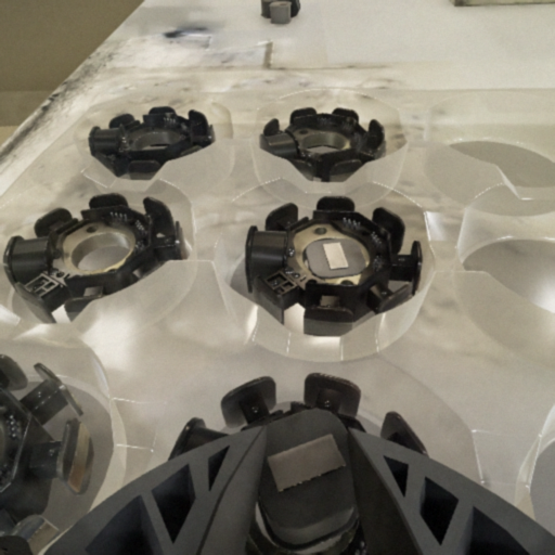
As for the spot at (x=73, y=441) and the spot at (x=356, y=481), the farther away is the spot at (x=73, y=441).
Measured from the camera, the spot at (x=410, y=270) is eight inches away.
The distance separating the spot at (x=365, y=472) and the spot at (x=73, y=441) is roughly four inches.
